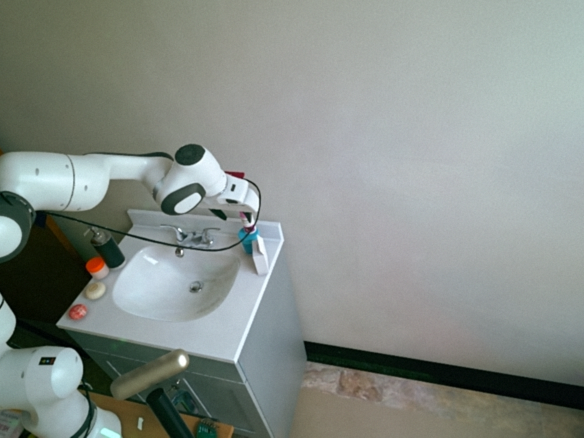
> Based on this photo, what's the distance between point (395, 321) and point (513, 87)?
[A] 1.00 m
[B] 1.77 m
A
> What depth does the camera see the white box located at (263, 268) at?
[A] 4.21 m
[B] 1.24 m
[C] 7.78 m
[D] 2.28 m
B
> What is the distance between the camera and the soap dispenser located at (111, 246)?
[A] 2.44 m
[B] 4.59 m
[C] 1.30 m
C
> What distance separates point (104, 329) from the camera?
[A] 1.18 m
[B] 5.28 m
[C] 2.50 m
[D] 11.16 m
A
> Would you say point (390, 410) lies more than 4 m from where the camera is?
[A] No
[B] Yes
A
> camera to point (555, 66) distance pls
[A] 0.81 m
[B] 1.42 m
A
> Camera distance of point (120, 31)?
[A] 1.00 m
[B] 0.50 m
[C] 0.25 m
A
